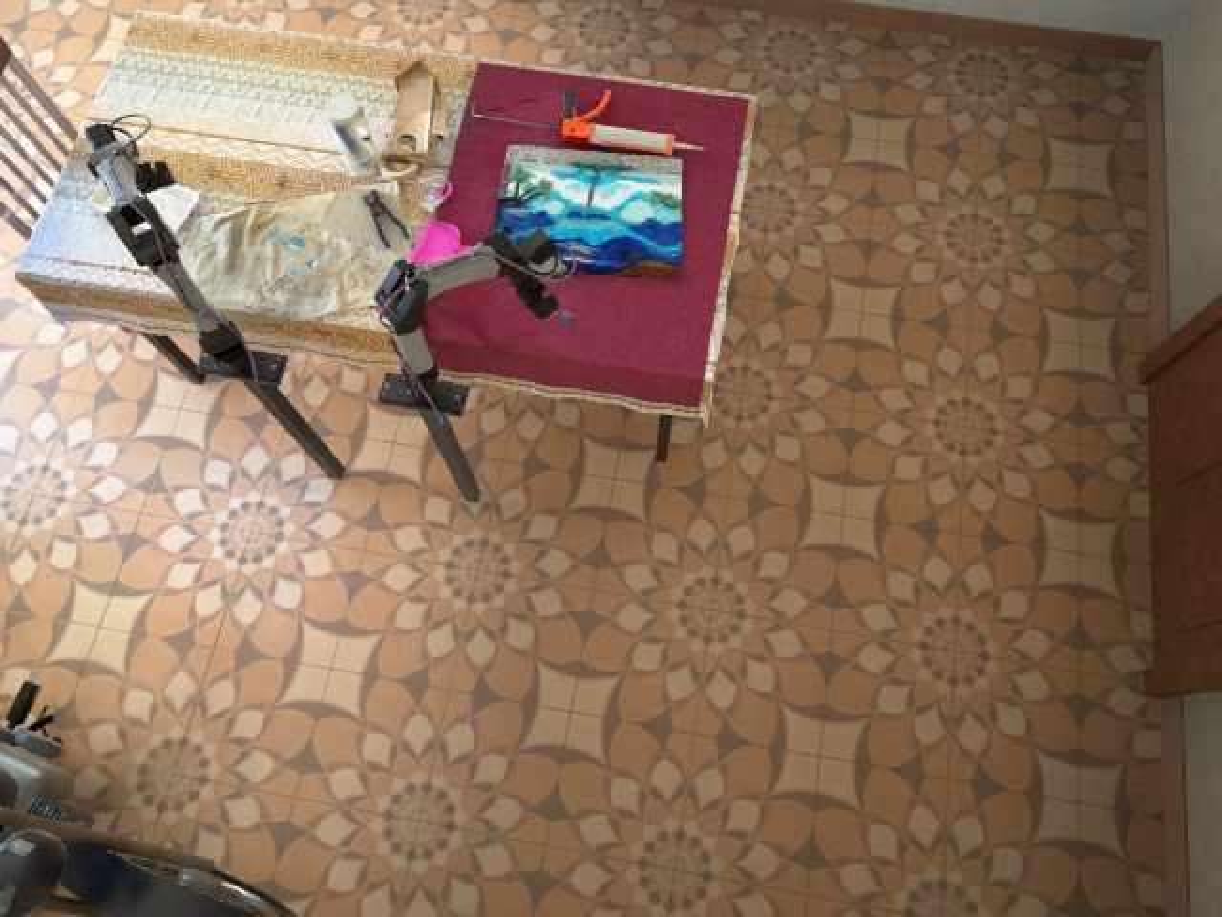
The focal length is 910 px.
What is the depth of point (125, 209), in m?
1.884
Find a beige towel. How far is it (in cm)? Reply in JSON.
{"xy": [251, 289], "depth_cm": 230.9}
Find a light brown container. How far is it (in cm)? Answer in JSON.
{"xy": [419, 123], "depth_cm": 242.5}
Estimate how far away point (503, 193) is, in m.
2.398
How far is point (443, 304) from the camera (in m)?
2.293
